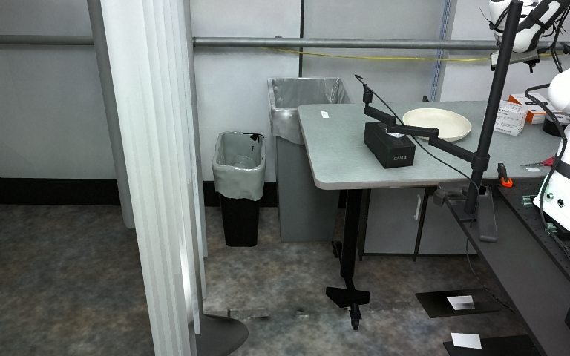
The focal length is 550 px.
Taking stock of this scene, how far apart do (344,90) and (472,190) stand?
105.6cm

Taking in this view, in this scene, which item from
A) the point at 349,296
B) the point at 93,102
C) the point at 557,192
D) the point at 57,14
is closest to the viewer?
the point at 557,192

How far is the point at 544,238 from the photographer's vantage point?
1469 mm

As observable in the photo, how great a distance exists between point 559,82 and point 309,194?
1335 mm

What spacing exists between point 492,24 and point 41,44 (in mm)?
1872

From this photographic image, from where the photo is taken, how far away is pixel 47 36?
241.7 centimetres

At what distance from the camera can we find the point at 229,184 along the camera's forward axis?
2432 millimetres

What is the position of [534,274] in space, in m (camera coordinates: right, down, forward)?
(0.619, 0.238, 1.368)

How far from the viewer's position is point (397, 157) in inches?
71.07

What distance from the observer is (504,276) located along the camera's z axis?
1.359 metres

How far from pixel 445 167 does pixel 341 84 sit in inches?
33.63

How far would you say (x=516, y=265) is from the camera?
54.87 inches

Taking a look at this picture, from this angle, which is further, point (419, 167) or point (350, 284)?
point (350, 284)

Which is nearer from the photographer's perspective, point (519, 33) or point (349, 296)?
point (519, 33)

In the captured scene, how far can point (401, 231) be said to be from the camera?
248.6 cm

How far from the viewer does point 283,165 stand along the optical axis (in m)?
2.436

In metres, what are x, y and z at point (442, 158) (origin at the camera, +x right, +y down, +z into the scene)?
(0.539, -0.067, 1.886)
